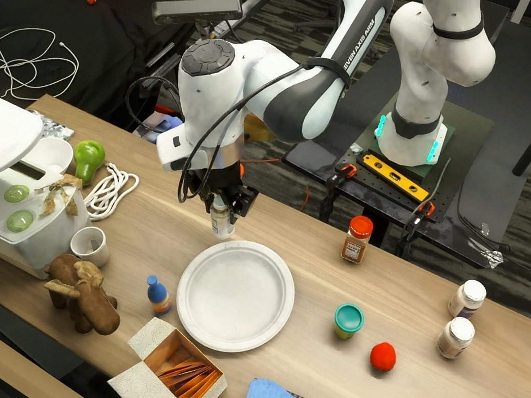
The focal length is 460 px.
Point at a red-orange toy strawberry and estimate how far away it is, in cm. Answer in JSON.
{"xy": [378, 358], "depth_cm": 76.7}
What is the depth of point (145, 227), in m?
0.956
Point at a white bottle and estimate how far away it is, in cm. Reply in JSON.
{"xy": [221, 224], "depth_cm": 82.3}
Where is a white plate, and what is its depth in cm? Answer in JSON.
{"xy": [217, 295], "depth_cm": 86.3}
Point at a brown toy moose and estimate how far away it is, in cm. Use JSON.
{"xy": [67, 275], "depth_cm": 75.0}
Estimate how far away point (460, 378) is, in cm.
79.1
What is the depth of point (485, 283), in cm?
208.4
